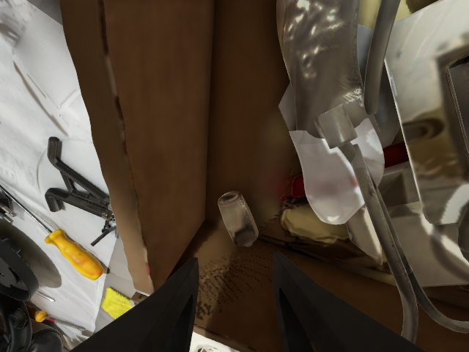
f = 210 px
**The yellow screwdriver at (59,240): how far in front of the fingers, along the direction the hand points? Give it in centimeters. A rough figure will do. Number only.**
12

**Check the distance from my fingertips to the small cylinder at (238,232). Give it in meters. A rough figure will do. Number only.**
0.03

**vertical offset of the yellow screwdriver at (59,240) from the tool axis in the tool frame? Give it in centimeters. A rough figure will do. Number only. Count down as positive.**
7

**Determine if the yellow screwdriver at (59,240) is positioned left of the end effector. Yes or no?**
yes

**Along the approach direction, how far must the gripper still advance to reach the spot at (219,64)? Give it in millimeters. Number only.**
36

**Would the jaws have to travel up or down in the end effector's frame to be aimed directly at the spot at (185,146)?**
up

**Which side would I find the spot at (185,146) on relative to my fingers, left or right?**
left

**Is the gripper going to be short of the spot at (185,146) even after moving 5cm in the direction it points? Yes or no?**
no

